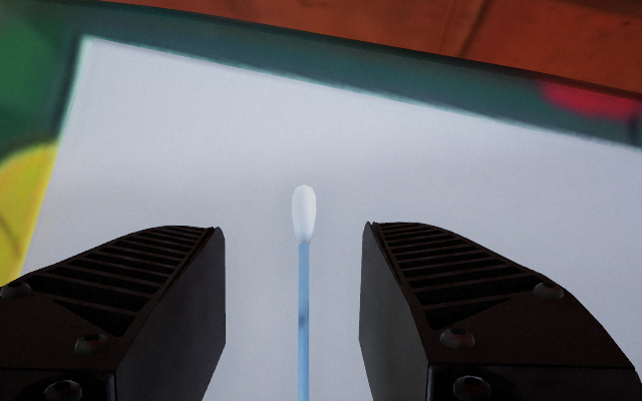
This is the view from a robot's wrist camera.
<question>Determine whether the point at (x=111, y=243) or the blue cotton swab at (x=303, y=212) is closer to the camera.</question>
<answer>the point at (x=111, y=243)</answer>
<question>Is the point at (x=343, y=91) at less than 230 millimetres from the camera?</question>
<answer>yes</answer>
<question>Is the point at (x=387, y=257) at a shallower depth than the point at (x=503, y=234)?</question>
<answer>yes</answer>
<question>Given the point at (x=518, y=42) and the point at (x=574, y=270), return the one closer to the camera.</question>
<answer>the point at (x=574, y=270)</answer>
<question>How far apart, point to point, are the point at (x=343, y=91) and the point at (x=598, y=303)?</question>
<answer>77 millimetres</answer>
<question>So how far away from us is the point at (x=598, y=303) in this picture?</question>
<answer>152 millimetres</answer>
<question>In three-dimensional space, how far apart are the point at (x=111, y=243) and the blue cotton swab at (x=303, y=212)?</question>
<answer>50 millimetres</answer>
